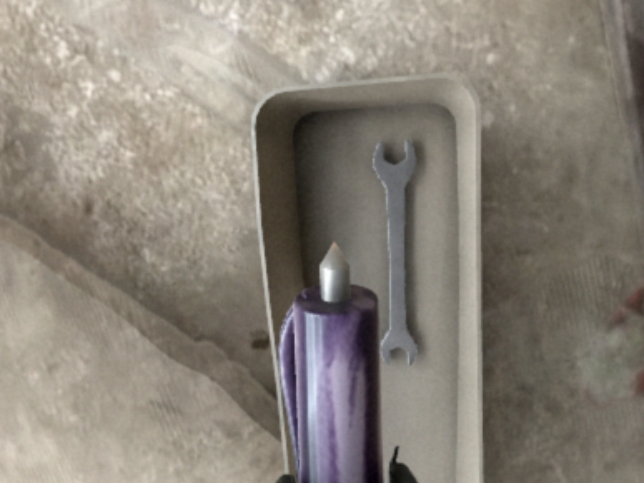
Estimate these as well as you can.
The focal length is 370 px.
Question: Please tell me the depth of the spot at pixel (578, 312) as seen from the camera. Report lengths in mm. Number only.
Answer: 177

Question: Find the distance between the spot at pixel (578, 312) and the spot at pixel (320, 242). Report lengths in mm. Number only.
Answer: 128

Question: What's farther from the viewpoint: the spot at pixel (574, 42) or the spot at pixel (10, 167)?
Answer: spot at pixel (10, 167)

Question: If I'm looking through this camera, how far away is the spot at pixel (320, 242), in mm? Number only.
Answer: 171

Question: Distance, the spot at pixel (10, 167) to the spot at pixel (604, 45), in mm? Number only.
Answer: 271

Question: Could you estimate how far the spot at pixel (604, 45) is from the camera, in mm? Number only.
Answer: 149

